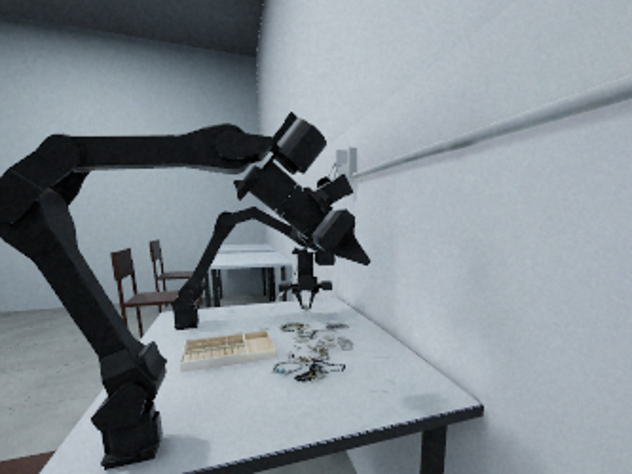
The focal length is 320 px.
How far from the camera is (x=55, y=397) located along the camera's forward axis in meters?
2.099

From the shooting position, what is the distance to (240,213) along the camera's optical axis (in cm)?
107.0

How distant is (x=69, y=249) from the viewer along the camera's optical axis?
1.507 feet

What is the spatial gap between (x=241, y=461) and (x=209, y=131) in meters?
0.462

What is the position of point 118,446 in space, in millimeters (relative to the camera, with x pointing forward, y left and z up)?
(455, 272, -305)

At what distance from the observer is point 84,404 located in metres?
1.983

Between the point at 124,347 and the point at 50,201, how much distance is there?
7.93 inches

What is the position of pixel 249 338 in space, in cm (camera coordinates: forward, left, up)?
(93.9, 17.8, -31.2)

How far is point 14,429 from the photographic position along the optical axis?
1.780 metres

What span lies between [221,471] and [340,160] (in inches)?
39.27

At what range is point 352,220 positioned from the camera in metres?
0.442

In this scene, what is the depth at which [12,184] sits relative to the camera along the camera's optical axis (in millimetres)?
418

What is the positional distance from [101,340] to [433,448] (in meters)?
0.599

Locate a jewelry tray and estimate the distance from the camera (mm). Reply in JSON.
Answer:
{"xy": [238, 353], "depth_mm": 808}

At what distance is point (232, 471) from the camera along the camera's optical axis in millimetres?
441
